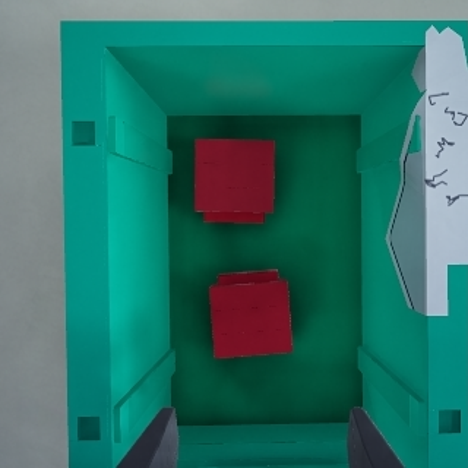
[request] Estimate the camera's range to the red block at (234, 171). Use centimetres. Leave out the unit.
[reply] 20.6
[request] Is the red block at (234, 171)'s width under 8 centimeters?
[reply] Yes.
